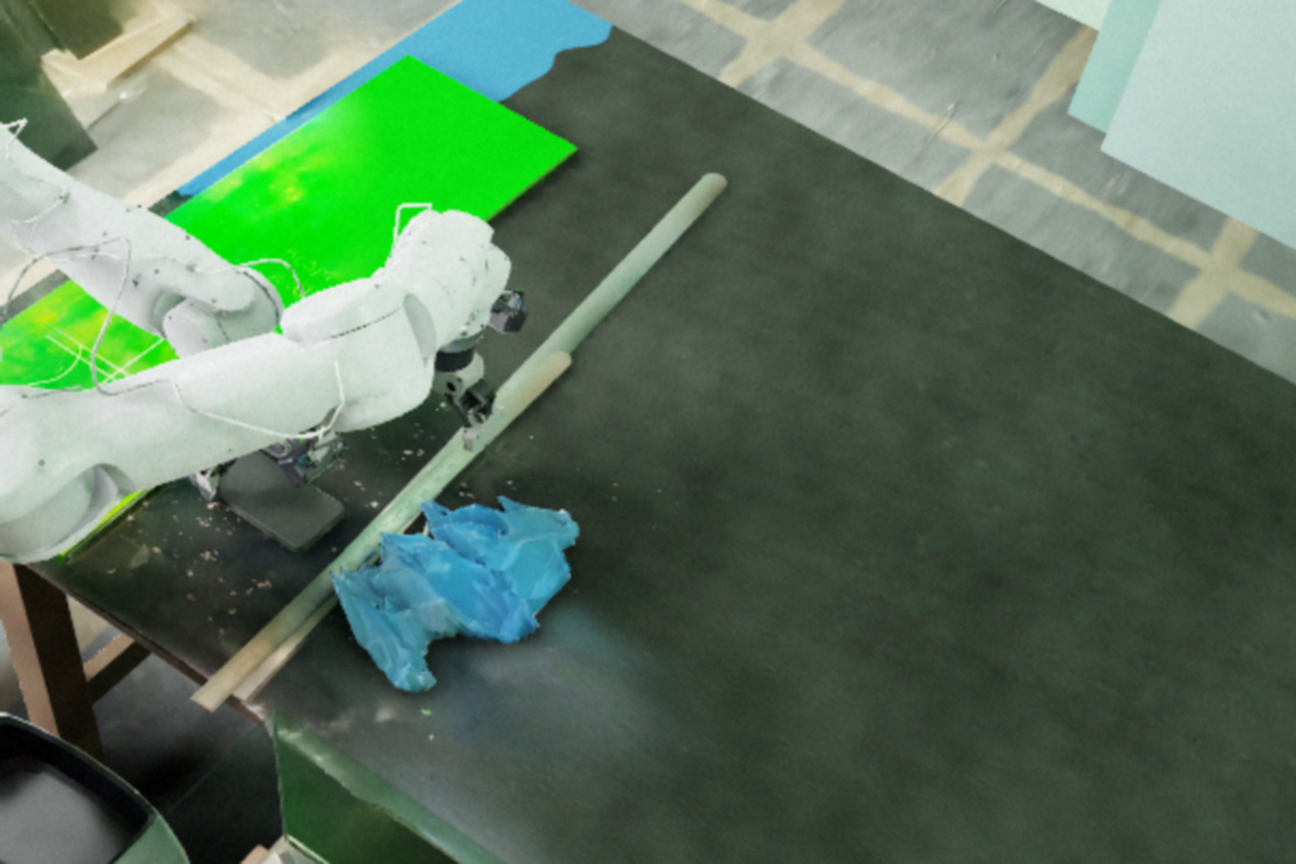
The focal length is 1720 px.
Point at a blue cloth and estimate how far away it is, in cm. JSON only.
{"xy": [499, 591], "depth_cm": 188.3}
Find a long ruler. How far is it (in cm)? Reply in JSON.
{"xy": [578, 328], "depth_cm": 220.0}
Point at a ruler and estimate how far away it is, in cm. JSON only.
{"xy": [516, 398], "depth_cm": 209.9}
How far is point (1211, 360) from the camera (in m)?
2.38
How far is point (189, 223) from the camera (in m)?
2.19
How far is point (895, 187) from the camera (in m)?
2.51
